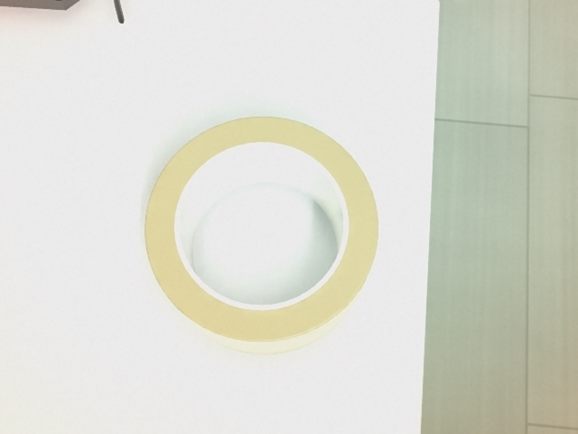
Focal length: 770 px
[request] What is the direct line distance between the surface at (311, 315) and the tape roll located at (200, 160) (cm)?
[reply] 8.6 centimetres
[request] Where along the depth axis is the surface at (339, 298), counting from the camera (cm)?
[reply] 33.4 centimetres
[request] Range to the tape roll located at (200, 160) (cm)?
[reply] 35.2 centimetres
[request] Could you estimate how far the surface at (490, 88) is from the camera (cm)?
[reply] 121.7 centimetres
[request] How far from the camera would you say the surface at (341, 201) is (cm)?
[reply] 34.6 centimetres
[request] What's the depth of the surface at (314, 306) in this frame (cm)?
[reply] 33.3 centimetres
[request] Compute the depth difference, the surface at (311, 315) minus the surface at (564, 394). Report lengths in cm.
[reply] -75.2 centimetres
